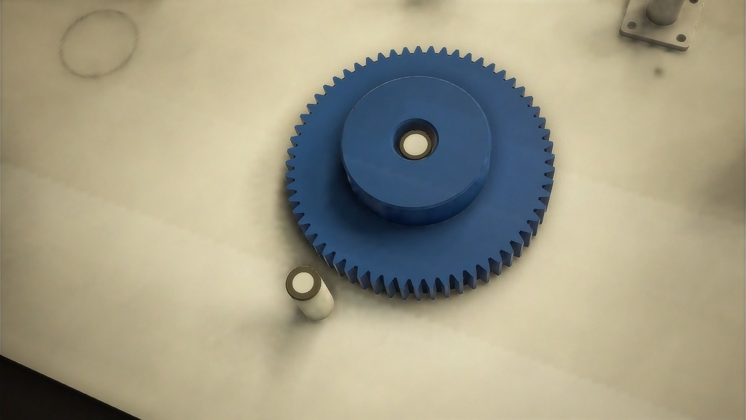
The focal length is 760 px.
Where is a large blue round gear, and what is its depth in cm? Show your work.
Location: (447, 217)
Edges: (290, 140), (547, 204)
Span in pixels = √((547 − 290)² + (204 − 140)²) = 265 px
Real span ≈ 6.3 cm
Depth = focal length × real span ÷ span in pixels = 760 × 6.3 ÷ 265 = 18.1 cm
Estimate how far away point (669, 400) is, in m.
0.160
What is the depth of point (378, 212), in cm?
17.0
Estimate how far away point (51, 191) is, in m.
0.197
